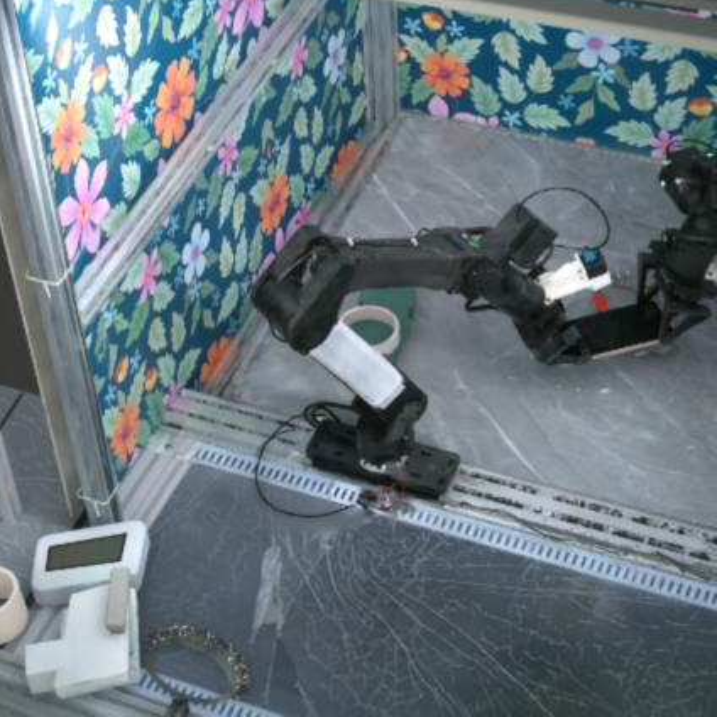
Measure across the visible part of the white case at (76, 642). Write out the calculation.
Actual size ≈ 14.3 cm
Opposite edges: (25, 653), (138, 629)
Size in the image = sqrt((138 - 25)^2 + (653 - 629)^2) = 116 px
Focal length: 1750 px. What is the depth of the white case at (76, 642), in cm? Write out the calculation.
Distance = focal length * actual size / size in the image = 1750 * 14.3 / 116 = 215.7 cm
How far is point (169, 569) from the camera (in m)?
2.261
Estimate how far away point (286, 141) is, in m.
2.677
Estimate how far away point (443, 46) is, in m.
2.846
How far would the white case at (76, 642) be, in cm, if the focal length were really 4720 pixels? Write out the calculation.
Distance = focal length * actual size / size in the image = 4720 * 14.3 / 116 = 581.9 cm
